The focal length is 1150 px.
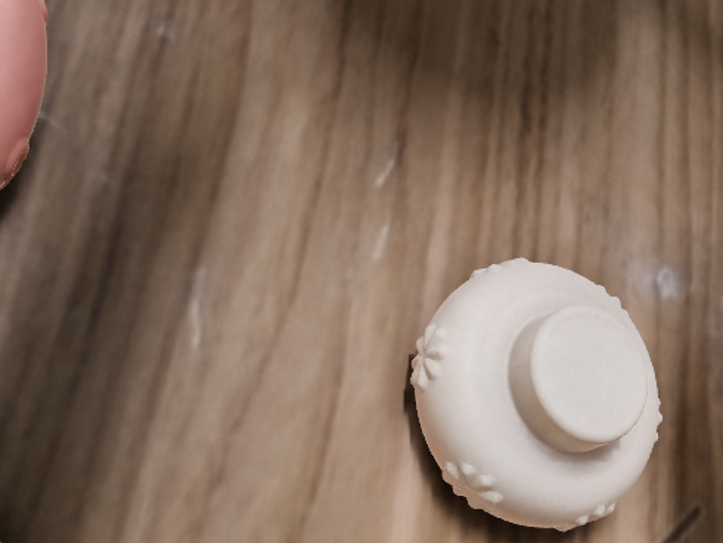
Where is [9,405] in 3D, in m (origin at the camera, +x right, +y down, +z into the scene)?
(-0.057, 0.022, 0.190)

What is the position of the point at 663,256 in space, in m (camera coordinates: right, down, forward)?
(0.069, -0.004, 0.258)

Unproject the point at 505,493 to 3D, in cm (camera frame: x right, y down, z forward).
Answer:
(2.6, 4.0, 20.7)

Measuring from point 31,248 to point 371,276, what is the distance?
0.06 metres

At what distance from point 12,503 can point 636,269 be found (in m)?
0.14

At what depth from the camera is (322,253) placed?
0.22 meters

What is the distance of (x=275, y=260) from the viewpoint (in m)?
0.22

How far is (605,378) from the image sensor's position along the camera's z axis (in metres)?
0.21

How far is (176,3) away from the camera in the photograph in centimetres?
22.4

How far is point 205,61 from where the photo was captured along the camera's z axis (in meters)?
0.22

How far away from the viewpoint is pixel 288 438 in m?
0.21

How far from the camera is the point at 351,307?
22.1cm

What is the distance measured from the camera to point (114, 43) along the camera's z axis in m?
0.22

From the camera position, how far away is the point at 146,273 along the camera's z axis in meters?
0.21

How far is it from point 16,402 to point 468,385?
0.252ft
